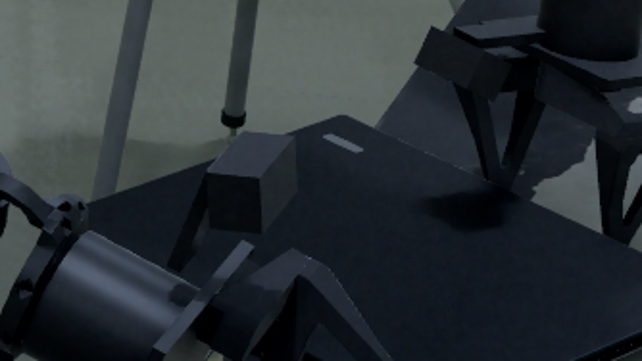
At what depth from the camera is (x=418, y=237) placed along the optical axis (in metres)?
1.812

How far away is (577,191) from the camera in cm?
190.3

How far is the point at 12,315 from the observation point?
4.447 ft

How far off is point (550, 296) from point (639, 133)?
0.100 meters

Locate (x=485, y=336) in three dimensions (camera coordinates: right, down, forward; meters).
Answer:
(0.083, 0.079, 1.707)

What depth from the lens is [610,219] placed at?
1805 millimetres

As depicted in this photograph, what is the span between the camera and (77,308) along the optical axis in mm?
1351

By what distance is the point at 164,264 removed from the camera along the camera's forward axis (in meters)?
1.783

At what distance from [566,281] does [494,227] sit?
0.073 m

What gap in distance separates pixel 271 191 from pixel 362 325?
10.6cm

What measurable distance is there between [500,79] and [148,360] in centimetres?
48.5

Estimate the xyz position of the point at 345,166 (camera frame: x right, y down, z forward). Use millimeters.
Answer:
(13, -8, 1895)

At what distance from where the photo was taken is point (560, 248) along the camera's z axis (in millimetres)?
1799

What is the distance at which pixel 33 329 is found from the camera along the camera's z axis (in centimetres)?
135.8

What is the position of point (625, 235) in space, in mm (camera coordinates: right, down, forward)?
(164, 29, 1821)

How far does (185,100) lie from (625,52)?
2.013 meters

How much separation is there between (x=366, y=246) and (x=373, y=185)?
77 millimetres

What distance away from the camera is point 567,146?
195.5cm
